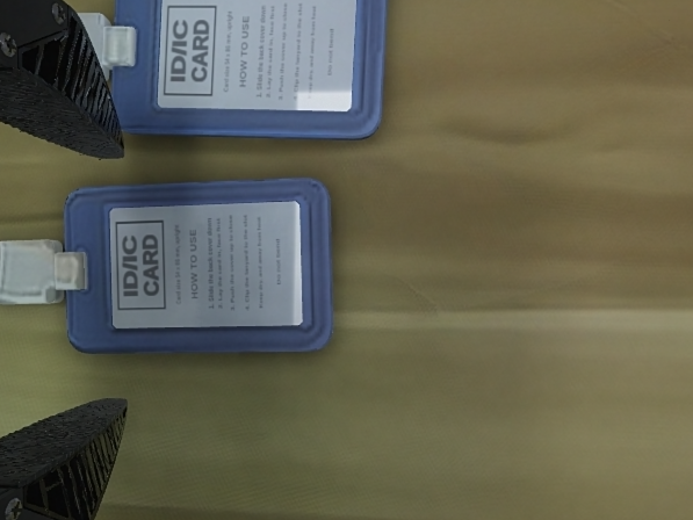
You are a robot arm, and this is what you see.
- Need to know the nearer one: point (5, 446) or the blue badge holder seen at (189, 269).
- Going with point (5, 446).
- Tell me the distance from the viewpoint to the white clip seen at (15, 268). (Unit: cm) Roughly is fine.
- Estimated at 21 cm.
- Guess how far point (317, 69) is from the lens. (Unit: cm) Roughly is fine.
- Roughly 21 cm.
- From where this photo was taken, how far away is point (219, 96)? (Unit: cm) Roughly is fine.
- About 21 cm.
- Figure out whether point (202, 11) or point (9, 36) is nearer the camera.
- Point (9, 36) is closest.
